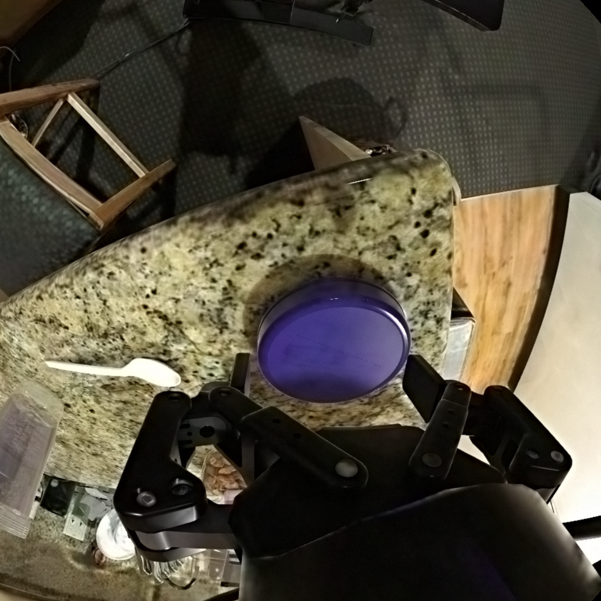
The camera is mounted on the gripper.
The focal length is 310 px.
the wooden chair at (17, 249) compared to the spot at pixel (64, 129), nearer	The wooden chair at (17, 249).
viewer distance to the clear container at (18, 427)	20.6 cm.
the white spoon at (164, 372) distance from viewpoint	24.4 cm.
